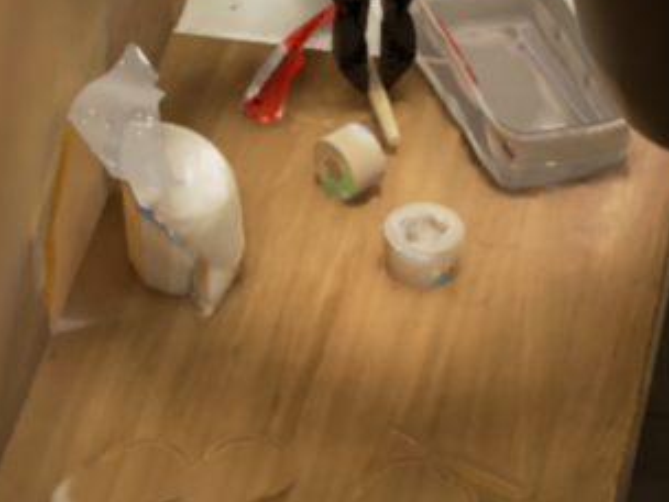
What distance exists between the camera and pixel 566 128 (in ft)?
9.825

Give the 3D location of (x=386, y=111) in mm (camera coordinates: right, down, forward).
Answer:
(45, -122, 3081)

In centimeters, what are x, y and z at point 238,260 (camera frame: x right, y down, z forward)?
(-7.9, 0.8, 293.8)

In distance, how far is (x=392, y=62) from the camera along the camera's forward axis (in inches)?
121.41

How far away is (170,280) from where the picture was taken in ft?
9.611

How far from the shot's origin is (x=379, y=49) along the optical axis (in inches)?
122.16

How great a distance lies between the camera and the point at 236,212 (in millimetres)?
2938

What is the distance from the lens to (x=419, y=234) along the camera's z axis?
9.691 ft

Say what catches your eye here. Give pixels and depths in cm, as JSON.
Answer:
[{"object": "off-white hollow cylinder", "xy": [340, 159], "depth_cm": 300.0}]

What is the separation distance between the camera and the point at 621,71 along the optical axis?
8.523 ft

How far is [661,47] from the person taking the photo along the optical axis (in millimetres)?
2553
